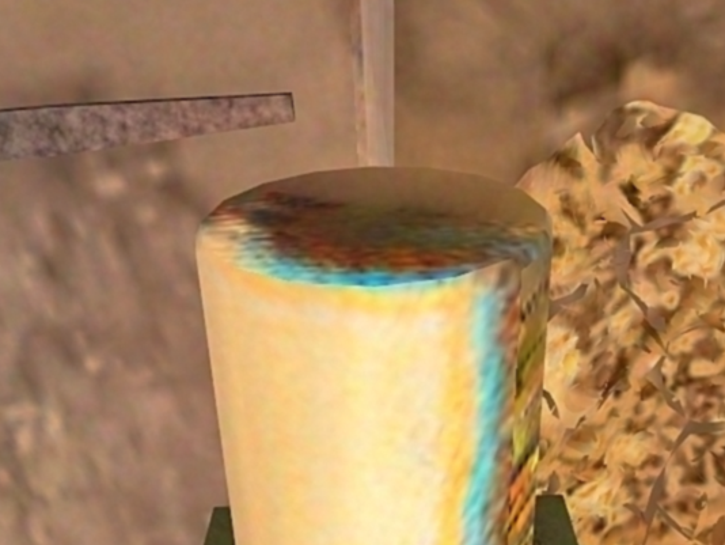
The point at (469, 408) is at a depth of 0.105 metres.
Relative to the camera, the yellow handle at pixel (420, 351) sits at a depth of 0.099 metres.
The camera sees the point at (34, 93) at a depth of 0.161 metres.
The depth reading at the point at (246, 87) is 0.158 metres.
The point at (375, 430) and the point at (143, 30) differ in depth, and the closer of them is the point at (375, 430).
